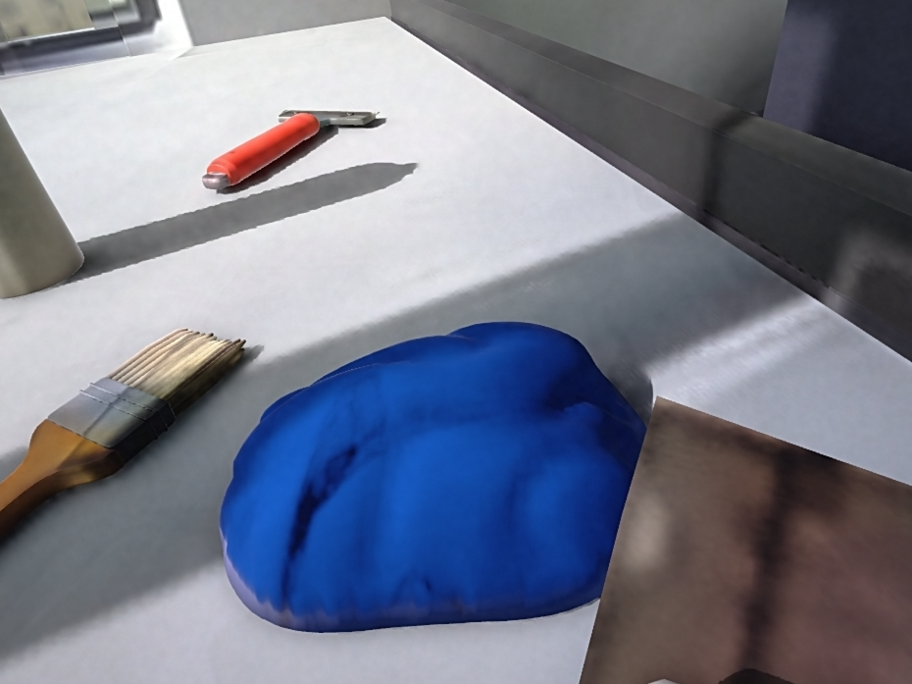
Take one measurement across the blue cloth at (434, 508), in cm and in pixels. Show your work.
Physical size: about 7.7 cm
Endpoints: (423, 337), (443, 624)
Size in the image = sqrt((443 - 423)^2 + (624 - 337)^2) = 288 px
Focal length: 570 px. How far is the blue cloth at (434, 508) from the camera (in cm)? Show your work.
Depth = focal length * physical size / size in the image = 570 * 7.7 / 288 = 15.2 cm
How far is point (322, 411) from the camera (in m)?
0.158
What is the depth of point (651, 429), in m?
0.090
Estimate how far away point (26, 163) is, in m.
0.325
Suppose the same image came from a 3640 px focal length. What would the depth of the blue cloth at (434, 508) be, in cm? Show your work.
Depth = focal length * physical size / size in the image = 3640 * 7.7 / 288 = 97.3 cm
